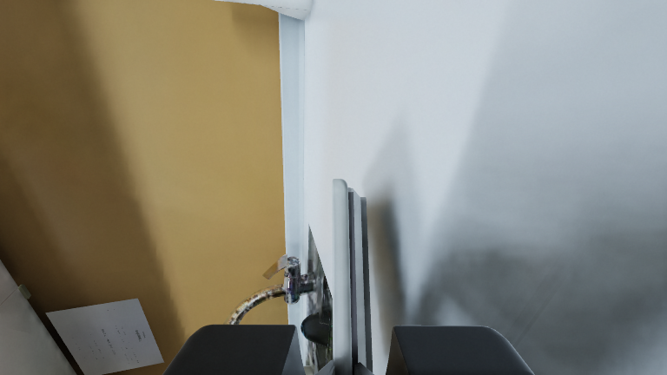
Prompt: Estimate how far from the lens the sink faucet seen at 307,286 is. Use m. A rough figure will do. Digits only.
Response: 0.65

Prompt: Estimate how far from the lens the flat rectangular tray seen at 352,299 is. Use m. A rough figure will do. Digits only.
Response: 0.13

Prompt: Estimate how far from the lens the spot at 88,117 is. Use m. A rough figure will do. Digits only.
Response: 0.49

